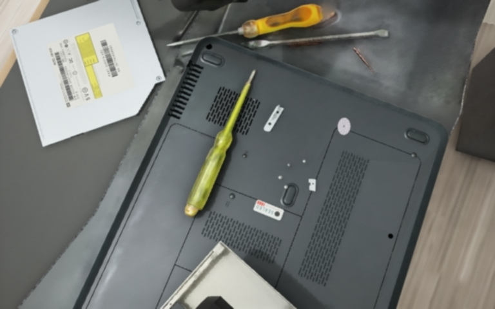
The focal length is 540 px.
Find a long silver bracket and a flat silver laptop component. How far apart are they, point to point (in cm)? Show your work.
Long silver bracket: pixel (274, 118), depth: about 48.3 cm
Flat silver laptop component: pixel (65, 59), depth: about 53.4 cm
Offset in the image plane: about 21.2 cm
Depth offset = 53.4 - 48.3 = 5.1 cm
Total distance = sqrt(offset in the image plane^2 + depth offset^2) = sqrt(21.2^2 + 5.1^2) = 21.8 cm
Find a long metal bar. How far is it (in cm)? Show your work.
Position in the image: (256, 43)
Opposite edges: (244, 45), (388, 34)
Span in the image = sqrt((388 - 244)^2 + (45 - 34)^2) = 144 px
Actual span: about 14.6 cm
Distance from the camera = focal length * actual span / span in the image = 540 * 14.6 / 144 = 54.8 cm
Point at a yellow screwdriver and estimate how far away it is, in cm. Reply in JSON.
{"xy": [312, 15], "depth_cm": 53.4}
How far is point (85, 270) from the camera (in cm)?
48.1
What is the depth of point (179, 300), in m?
0.402
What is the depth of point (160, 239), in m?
0.453
